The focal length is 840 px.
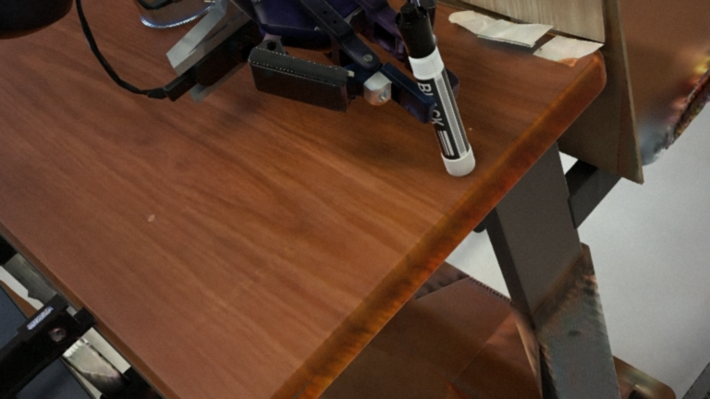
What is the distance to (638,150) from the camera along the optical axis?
0.611 metres

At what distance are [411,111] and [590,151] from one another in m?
0.230

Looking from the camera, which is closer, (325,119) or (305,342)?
(305,342)

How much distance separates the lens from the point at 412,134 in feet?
1.813

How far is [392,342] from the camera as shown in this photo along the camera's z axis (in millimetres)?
1300

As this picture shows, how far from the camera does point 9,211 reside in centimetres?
64.9

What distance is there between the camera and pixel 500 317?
4.148 feet

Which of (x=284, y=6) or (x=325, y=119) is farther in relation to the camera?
(x=325, y=119)

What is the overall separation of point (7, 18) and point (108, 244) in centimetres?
16.3

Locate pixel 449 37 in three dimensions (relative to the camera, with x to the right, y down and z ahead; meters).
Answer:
(0.069, -0.118, 0.609)

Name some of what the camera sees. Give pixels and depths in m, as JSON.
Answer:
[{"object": "marker", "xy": [456, 135], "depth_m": 0.488}]

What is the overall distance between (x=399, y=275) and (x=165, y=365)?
147 mm

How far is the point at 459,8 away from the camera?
62.8 centimetres

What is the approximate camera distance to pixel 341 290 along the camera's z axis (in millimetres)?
484

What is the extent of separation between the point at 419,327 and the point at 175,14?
714 millimetres

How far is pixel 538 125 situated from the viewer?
0.522 m

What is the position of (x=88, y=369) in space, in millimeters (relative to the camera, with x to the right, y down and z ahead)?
(-176, 113, 553)

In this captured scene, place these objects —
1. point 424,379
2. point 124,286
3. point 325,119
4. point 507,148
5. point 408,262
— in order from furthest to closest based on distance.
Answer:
point 424,379, point 325,119, point 124,286, point 507,148, point 408,262
